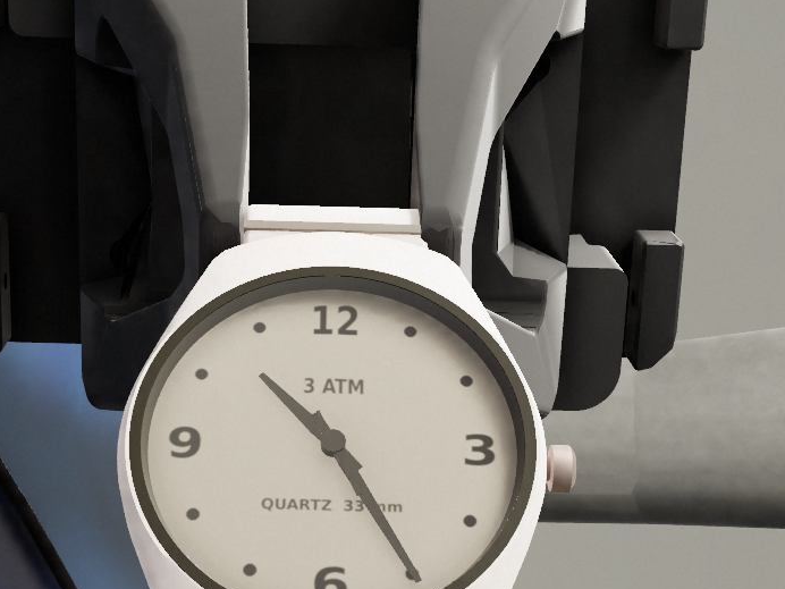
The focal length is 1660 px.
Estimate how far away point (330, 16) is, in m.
0.21
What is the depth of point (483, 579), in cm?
12.5
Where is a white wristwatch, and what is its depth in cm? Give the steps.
Location: (280, 452)
Opposite edges: (144, 571), (518, 571)
Size in the image = 518 − 144 = 374 px
Real size ≈ 2.8 cm
Depth = focal length × real size / size in the image = 1660 × 2.8 / 374 = 12.4 cm
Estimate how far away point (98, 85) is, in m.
0.21
